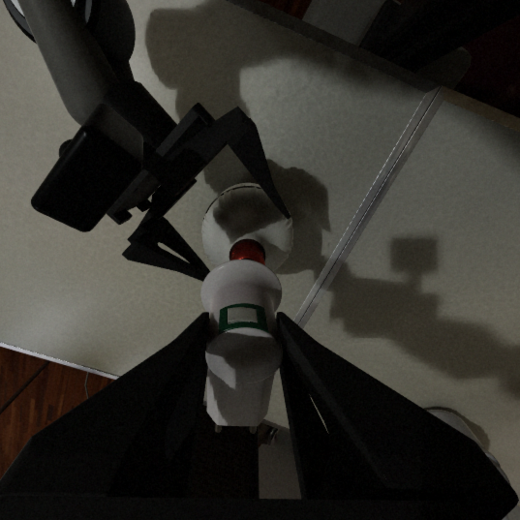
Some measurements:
Prompt: Hey, how wide's the white plug adapter @ 229,307?
A: 1.4 cm B: 3.0 cm
Response: B: 3.0 cm

Prompt: What's the overall length of the white plug adapter @ 229,307?
A: 13.2 cm B: 8.2 cm C: 33.7 cm D: 21.0 cm
Response: B: 8.2 cm

Prompt: Guess how far the white plug adapter @ 229,307 is from the lens.
A: 10.1 cm B: 17.8 cm
Response: A: 10.1 cm

